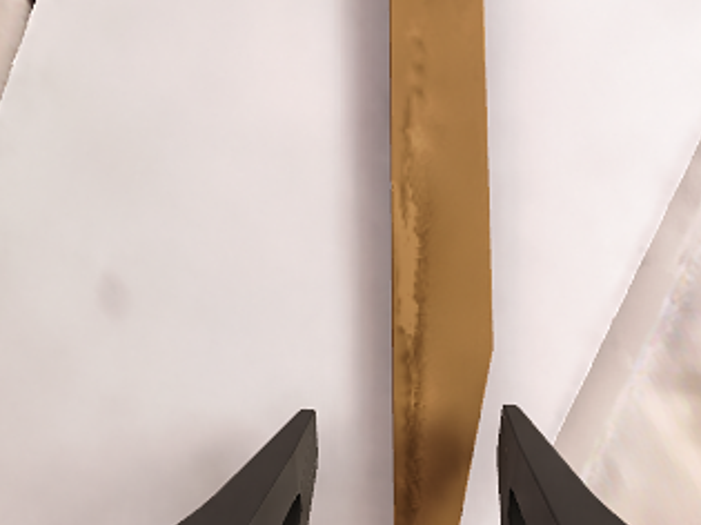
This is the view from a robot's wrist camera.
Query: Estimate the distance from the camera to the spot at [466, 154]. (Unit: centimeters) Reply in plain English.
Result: The spot at [466, 154] is at a depth of 10.6 cm.
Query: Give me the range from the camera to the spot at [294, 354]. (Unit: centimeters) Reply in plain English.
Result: From the viewpoint of this photo, the spot at [294, 354] is 13.0 cm away.
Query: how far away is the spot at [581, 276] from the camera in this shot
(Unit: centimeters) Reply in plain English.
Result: In this image, the depth of the spot at [581, 276] is roughly 11.9 cm.
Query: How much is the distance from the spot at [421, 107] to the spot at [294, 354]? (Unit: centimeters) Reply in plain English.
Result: As the crow flies, the spot at [421, 107] to the spot at [294, 354] is 6.3 cm.
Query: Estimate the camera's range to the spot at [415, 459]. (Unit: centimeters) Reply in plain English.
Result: The camera sees the spot at [415, 459] at a depth of 12.2 cm.
